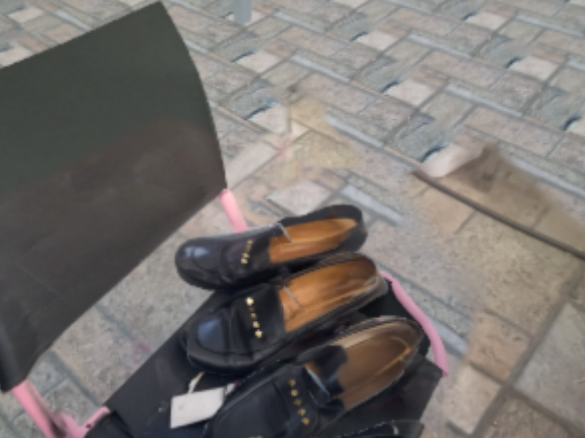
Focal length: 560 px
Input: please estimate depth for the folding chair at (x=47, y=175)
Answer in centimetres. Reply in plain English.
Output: The depth is 62.8 cm.
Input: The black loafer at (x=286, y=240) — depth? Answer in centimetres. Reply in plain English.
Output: Looks like 85.4 cm.
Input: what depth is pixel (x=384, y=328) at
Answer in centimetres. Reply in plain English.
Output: Approximately 74.0 cm.
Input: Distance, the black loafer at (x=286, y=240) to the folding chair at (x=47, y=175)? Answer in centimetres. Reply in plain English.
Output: I'd say 36.1 cm.
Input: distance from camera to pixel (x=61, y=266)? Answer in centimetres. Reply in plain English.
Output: I'd estimate 66.8 cm.
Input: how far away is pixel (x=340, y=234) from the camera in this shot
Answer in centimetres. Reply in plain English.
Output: 85.3 cm or so.
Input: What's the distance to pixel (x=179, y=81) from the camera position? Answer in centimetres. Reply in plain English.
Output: I'd say 73.9 cm.
